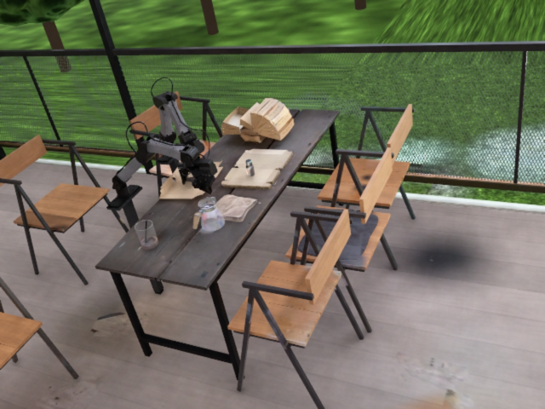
(1) I want to know how far the chair located at (276, 308) is from the camera. Use m. Roughly is fine. Digits only.
Solution: 2.5
(2) Let me know the depth of the point at (318, 220). Use m. Roughly is fine. Digits only.
Solution: 2.6
(3) Let me know the depth of the point at (290, 317). Use m. Roughly is fine. Digits only.
Solution: 2.5
(4) Which is closer: the point at (355, 221), the point at (62, 197)?
Solution: point at (355, 221)
